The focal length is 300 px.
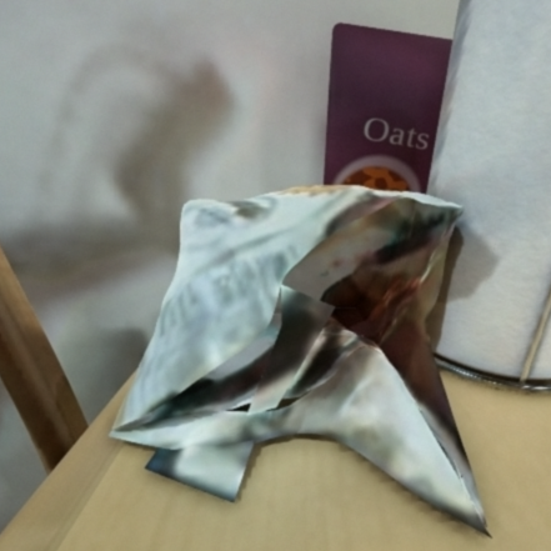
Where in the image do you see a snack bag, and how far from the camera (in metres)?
(228,331), 0.142 metres

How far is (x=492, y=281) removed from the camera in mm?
174

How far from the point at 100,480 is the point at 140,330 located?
0.458 meters

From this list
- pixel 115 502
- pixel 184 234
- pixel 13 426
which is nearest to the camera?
pixel 115 502

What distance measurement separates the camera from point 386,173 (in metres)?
0.326

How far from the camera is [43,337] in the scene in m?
0.378

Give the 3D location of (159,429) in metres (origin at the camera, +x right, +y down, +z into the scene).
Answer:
(-0.053, 0.075, 0.148)

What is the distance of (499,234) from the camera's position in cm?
16.9

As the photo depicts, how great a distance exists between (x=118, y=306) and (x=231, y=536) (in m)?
0.511

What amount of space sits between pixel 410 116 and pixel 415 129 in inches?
0.52

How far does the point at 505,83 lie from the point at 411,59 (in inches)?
7.09

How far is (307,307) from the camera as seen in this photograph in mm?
144

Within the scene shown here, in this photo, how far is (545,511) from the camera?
3.88 inches

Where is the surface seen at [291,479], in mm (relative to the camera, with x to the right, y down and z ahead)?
(9, 92, 126)

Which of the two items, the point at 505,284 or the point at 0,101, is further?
the point at 0,101

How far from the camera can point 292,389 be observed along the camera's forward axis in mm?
148

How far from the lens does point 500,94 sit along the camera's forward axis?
6.44 inches
